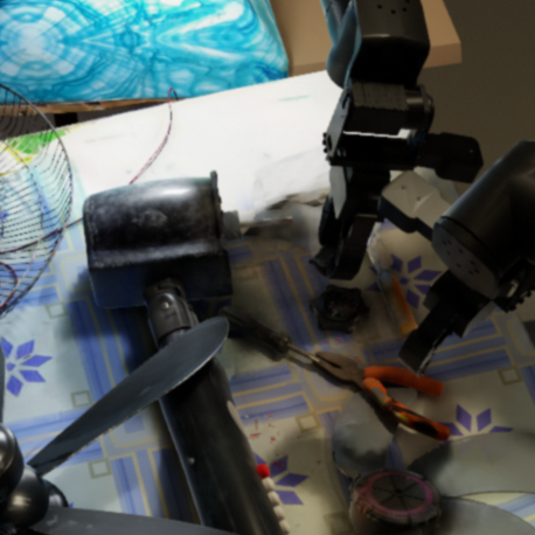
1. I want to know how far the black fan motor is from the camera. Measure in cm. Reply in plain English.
It's roughly 193 cm from the lens.
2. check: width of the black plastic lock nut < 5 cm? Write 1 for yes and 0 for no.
0
